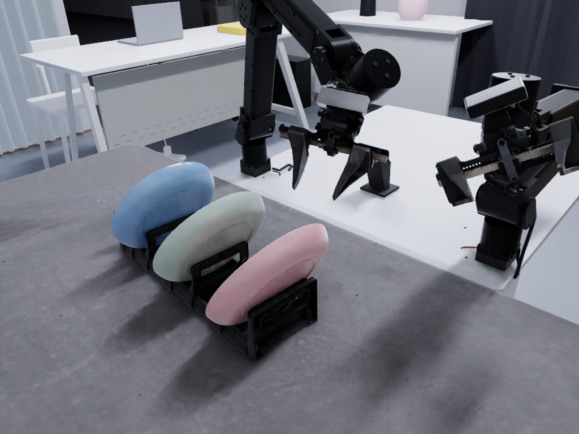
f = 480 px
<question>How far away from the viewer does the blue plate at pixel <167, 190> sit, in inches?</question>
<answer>29.7 inches.</answer>
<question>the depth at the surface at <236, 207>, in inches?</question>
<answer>26.5 inches.</answer>
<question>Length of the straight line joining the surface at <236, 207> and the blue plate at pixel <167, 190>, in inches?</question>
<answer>5.7 inches.</answer>
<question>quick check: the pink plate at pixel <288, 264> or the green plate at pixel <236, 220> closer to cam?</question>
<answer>The pink plate.</answer>
